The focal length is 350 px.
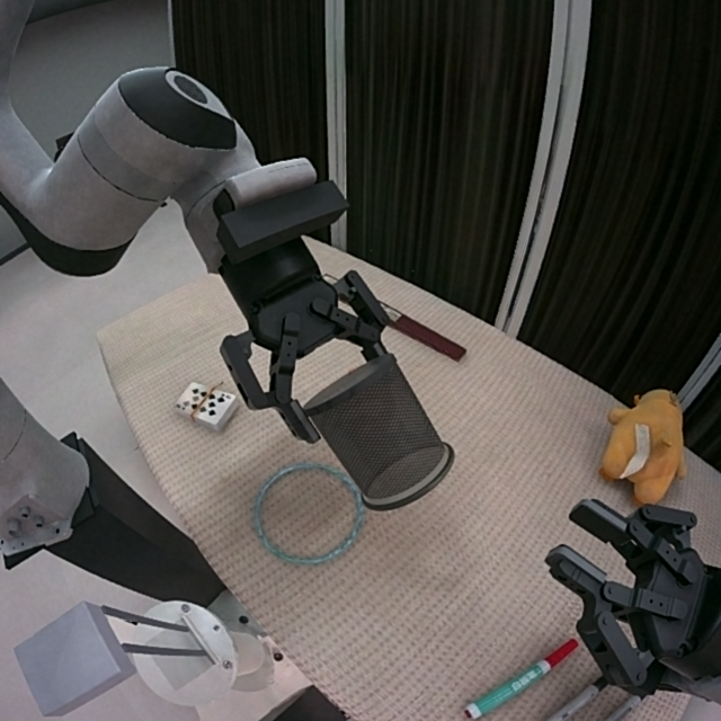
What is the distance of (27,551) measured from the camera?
0.284 meters

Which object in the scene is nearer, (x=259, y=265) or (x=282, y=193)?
(x=282, y=193)

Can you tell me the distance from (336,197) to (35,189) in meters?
0.236

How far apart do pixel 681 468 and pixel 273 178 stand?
1.996ft

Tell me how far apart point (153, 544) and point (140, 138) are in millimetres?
619

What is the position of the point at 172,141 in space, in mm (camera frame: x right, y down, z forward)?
(-114, -133, 164)

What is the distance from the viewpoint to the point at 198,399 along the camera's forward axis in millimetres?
485

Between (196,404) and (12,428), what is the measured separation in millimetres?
272

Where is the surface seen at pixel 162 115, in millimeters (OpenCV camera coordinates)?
(-117, -145, 150)

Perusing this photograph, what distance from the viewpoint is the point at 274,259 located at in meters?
0.246

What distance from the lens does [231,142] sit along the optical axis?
21.7 centimetres

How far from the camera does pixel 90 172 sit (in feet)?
0.506

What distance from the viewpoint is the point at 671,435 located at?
0.325m

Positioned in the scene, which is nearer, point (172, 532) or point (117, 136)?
point (117, 136)

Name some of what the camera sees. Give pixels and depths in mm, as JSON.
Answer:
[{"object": "red capped pen", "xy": [497, 700], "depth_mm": 211}, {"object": "folded fan", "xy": [442, 343], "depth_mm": 587}, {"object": "mesh cup", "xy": [373, 400], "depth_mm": 241}, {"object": "yellow plush toy", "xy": [650, 437], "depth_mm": 333}]

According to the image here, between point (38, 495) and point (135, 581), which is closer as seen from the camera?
point (38, 495)

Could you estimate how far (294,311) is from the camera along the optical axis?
0.275 m

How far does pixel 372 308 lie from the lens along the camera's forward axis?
1.016ft
